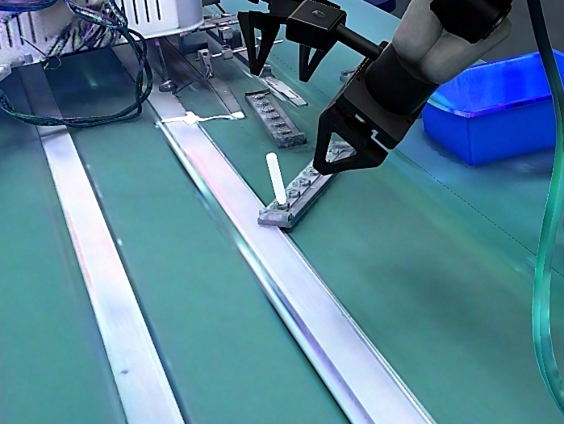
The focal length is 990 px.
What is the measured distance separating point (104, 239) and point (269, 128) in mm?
326

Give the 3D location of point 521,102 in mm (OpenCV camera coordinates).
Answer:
(276, -126, 1134)

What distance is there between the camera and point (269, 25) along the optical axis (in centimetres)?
125.2

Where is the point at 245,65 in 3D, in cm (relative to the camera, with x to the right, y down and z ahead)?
(-6.1, -24.5, 163.3)

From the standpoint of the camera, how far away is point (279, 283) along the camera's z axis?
956 mm

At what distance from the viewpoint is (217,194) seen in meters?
1.162

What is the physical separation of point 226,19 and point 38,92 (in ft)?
1.129

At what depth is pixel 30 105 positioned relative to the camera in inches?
61.76

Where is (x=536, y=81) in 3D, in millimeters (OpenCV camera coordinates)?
(334, -172, 1295)

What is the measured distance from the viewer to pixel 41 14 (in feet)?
4.694

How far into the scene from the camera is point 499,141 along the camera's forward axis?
3.792 feet

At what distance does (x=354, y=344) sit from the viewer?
0.847 metres

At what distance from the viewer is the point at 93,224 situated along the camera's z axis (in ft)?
3.715

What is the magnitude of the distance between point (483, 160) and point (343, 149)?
17.5 centimetres

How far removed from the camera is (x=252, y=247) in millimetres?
1029
